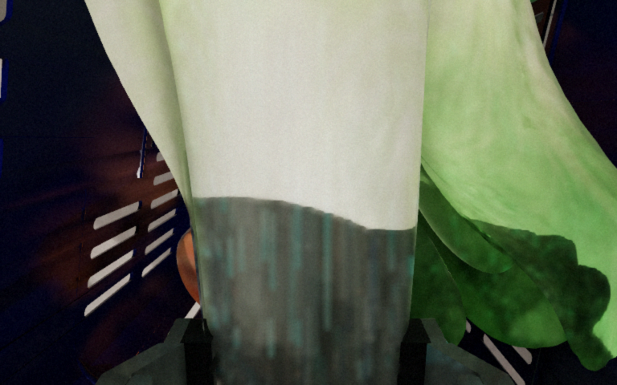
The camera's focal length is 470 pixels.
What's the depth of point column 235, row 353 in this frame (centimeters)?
approximately 13.5 cm
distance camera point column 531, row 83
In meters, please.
approximately 0.170 m
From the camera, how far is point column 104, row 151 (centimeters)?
approximately 22.8 cm
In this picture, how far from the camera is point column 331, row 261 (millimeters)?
approximately 123 mm
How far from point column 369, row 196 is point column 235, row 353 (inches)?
approximately 2.4 in
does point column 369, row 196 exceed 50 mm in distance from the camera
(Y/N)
Y
